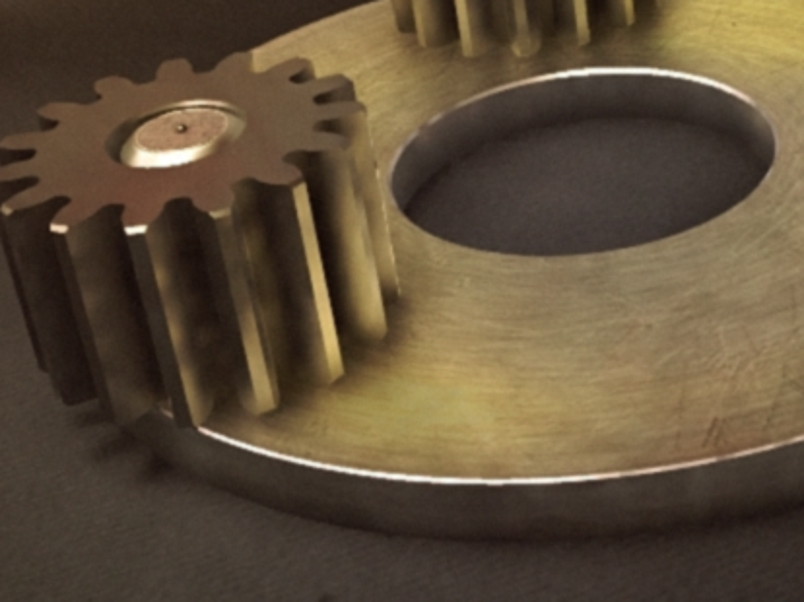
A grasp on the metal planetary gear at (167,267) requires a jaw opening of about 4.1 cm.
